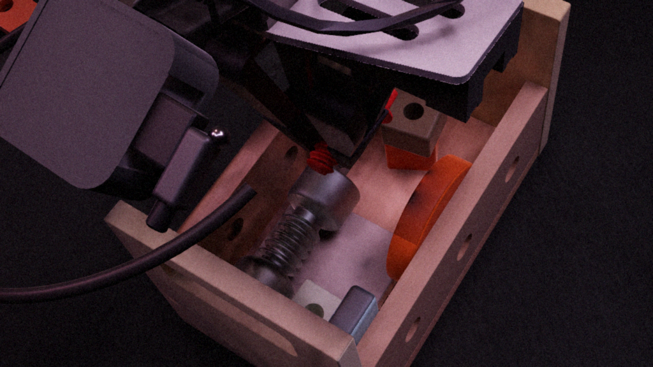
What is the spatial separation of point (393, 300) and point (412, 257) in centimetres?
2.5

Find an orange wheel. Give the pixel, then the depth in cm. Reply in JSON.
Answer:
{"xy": [405, 239], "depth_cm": 39.8}

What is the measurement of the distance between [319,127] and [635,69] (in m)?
0.289

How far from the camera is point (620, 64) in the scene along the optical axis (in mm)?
520

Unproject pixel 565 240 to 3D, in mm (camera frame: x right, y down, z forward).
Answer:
(135, 32, 467)

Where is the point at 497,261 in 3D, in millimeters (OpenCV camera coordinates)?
(97, 44, 467)

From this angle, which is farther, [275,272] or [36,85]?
[275,272]

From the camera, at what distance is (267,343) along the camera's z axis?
1.235 ft

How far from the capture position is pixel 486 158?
1.370 ft

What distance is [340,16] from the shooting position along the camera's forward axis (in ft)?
0.842

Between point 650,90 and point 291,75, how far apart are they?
0.869 ft

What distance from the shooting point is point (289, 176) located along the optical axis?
478mm

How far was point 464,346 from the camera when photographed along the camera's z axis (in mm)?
445

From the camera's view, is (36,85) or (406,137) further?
(406,137)

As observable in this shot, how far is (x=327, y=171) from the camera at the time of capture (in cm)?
36.3

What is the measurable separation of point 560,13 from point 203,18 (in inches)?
8.53

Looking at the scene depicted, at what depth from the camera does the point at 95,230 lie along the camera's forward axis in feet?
1.680

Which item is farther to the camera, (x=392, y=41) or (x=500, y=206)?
(x=500, y=206)
